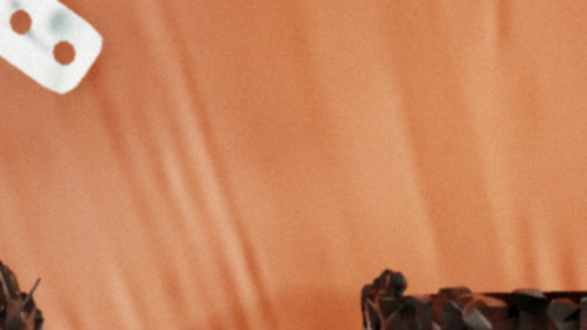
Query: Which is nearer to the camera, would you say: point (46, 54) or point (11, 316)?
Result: point (11, 316)
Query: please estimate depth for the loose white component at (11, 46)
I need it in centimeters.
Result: 11.6
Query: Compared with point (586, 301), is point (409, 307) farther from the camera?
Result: yes
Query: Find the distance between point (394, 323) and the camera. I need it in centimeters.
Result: 7.1
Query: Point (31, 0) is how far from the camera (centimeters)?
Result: 11.5
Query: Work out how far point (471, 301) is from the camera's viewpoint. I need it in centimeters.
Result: 5.3
